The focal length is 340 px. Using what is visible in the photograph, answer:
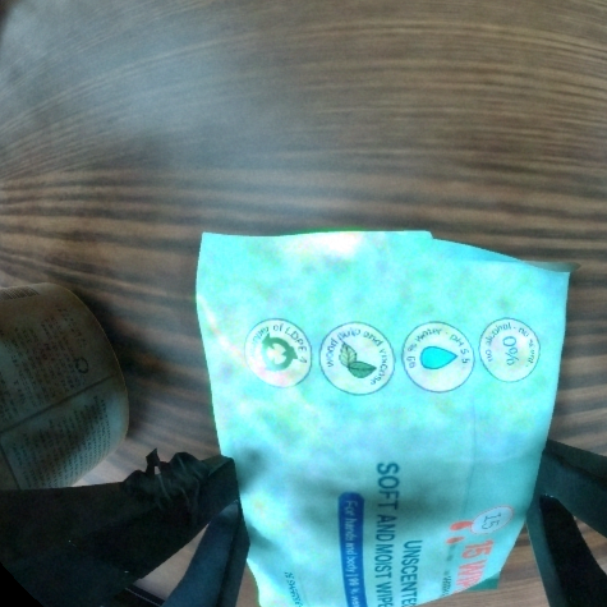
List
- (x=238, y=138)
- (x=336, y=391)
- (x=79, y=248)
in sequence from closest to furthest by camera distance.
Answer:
(x=336, y=391) < (x=238, y=138) < (x=79, y=248)

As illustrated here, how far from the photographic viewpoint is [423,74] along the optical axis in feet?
0.211

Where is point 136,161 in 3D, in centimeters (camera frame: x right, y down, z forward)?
(-5.2, -3.9, 9.0)

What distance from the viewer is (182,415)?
0.103m

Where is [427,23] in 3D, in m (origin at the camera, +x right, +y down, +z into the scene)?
(0.028, -0.069, 0.061)

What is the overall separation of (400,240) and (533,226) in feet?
0.115

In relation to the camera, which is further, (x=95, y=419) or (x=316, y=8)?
(x=95, y=419)

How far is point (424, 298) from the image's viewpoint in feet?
0.205

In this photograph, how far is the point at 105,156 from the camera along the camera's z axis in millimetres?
93

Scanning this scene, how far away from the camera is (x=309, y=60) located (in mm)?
71

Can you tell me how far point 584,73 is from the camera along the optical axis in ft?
0.168

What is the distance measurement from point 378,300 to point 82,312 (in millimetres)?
92

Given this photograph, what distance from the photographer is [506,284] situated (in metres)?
0.060

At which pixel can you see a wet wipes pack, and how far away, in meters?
(329, 441), 0.059 meters

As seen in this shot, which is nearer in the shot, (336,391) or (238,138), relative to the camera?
(336,391)

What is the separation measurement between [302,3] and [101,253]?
9.6 centimetres

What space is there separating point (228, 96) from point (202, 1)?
3.9cm

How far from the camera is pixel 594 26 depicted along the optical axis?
1.79 inches
